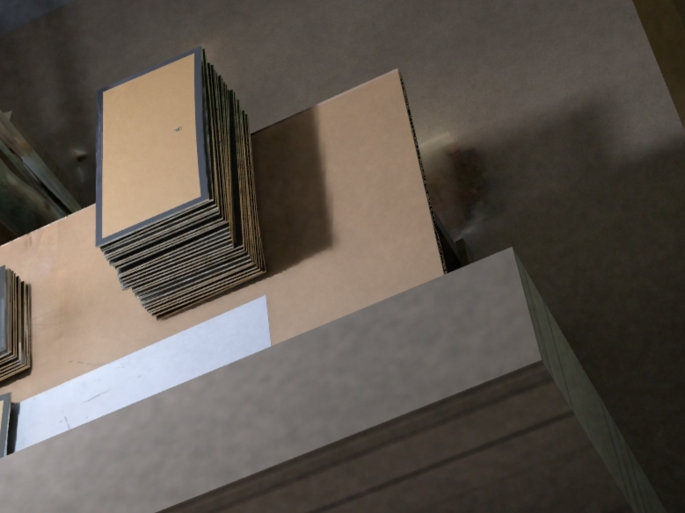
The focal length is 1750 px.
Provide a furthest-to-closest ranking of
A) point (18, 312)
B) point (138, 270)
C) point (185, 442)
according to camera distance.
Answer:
point (18, 312) > point (138, 270) > point (185, 442)

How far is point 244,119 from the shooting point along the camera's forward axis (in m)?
4.556

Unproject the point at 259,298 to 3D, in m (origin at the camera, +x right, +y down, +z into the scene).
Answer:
(-0.196, 0.099, 4.158)

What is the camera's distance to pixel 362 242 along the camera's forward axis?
4.123 m

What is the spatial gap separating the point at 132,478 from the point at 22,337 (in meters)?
1.193

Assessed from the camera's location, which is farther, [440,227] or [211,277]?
[440,227]

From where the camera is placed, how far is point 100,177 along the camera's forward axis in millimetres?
4254

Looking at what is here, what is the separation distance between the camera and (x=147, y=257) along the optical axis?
13.593 feet

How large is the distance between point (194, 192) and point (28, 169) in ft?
5.840

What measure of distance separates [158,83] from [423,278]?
36.32 inches

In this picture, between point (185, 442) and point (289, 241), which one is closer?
point (185, 442)

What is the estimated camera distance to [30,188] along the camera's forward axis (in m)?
5.734

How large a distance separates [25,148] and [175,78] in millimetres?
1393

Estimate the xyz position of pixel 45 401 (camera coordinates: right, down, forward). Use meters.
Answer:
(-0.724, 0.354, 4.263)

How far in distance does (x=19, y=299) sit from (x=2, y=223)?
4.730ft

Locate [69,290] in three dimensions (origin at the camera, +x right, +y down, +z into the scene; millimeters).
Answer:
(-703, 87, 4499)

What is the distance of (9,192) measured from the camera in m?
5.621

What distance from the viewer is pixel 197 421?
131.27 inches

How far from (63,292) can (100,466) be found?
47.11 inches

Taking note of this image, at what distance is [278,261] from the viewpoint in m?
4.214

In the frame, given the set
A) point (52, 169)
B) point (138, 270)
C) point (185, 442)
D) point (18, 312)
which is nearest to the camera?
point (185, 442)

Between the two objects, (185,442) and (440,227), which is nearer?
(185,442)

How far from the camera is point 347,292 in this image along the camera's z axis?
13.250 ft
